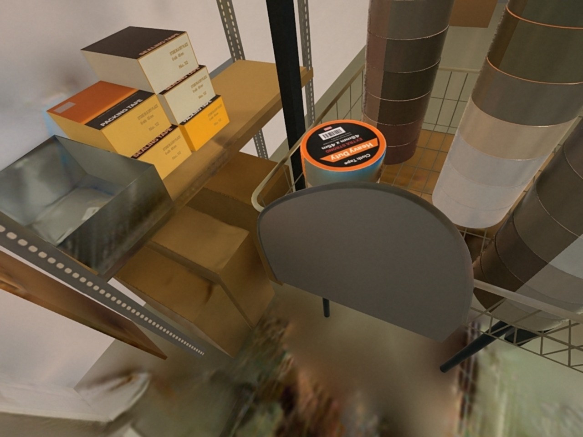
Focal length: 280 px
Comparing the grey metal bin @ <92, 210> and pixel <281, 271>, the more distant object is the grey metal bin @ <92, 210>.
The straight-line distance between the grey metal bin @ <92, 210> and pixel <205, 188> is 274 mm.
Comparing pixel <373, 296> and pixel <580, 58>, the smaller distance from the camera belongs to pixel <580, 58>.
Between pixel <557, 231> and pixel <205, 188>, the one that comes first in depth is pixel <557, 231>.
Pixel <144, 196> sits 574 mm from the camera.
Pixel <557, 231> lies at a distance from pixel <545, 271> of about 56 mm.
